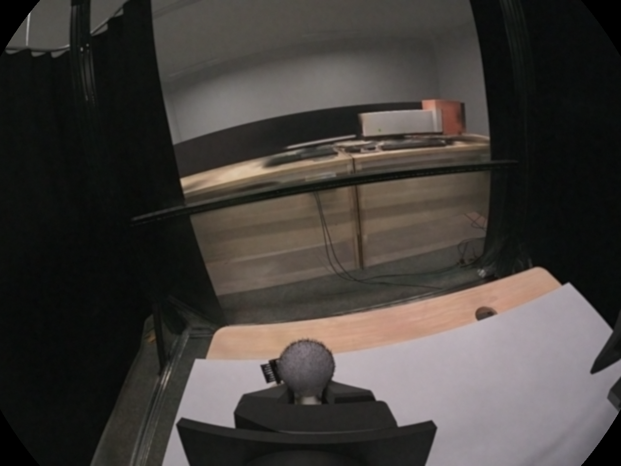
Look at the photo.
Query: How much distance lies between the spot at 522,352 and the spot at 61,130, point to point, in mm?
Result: 1957 mm
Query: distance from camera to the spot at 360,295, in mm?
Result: 1429 mm
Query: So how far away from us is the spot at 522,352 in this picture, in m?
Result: 0.256 m
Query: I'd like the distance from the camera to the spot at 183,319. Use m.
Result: 1.440 m
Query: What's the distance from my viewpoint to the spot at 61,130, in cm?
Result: 77.5 cm
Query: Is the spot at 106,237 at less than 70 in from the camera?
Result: Yes
